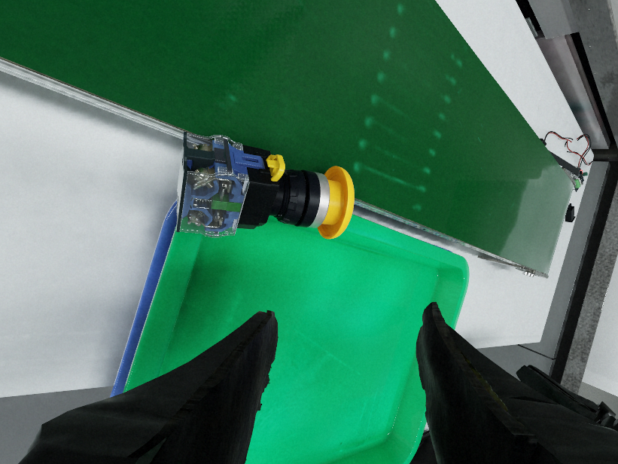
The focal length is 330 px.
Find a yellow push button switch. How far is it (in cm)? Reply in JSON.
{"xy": [225, 187], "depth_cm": 12.8}
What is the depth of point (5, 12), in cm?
9.8
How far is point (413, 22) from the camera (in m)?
0.212
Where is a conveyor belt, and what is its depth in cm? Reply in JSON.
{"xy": [6, 65], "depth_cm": 10.2}
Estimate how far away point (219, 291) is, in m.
0.208
